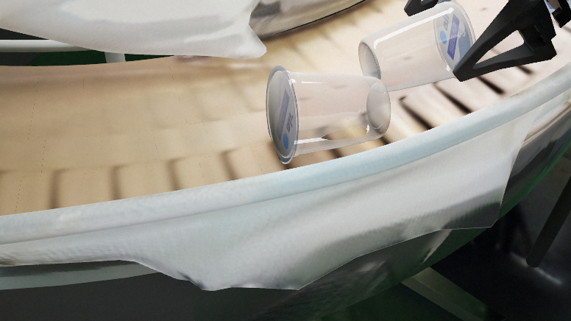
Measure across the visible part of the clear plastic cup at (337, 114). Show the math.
Physical span ≈ 9.9 cm
Endpoints: (266, 114), (390, 114)
Span in the image = 390 − 266 = 124 px
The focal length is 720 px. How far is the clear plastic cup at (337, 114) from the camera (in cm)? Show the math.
Distance = focal length × physical span / span in the image = 720 × 9.9 / 124 = 57.5 cm
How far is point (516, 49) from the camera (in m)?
0.582
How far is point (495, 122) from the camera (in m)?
0.544
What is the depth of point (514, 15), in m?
0.536
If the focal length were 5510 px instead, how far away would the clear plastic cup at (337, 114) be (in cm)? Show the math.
Distance = focal length × physical span / span in the image = 5510 × 9.9 / 124 = 439.9 cm
